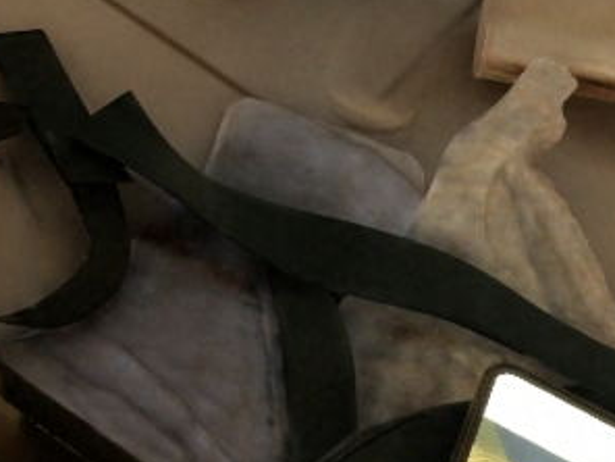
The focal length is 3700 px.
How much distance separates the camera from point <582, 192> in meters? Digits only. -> 1.41
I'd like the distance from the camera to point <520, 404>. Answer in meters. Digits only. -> 1.28
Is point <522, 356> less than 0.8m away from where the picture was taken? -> nope
